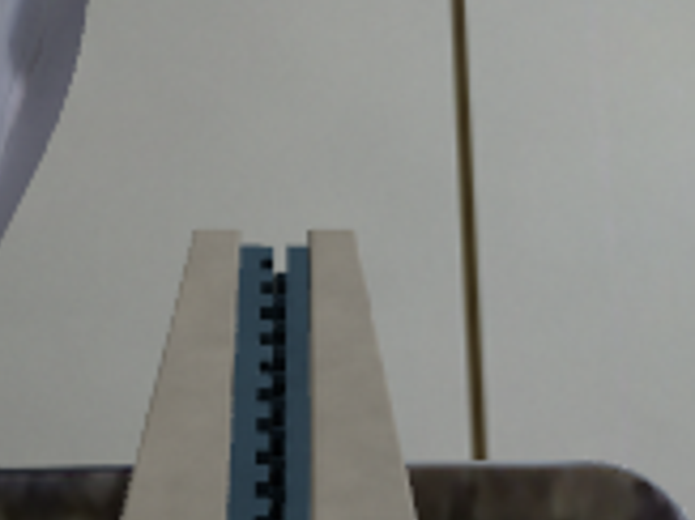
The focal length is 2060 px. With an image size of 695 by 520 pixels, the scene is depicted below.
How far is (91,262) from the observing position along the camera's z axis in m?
1.316

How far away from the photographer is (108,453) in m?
1.273

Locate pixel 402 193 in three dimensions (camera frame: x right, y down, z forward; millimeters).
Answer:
(36, -43, 1337)

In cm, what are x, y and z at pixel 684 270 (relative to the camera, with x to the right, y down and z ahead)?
(21.5, 0.7, 132.4)

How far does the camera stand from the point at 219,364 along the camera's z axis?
6.55 inches

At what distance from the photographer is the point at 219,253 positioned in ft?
0.597

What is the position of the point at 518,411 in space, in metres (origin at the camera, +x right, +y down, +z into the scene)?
(0.106, 0.094, 1.289)

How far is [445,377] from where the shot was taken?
1295 mm

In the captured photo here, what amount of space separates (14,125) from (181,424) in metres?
0.380

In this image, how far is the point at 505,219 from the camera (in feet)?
4.374

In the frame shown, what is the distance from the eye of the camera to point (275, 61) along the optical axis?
136.8cm

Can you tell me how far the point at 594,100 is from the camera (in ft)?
4.475

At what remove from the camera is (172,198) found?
1332 mm
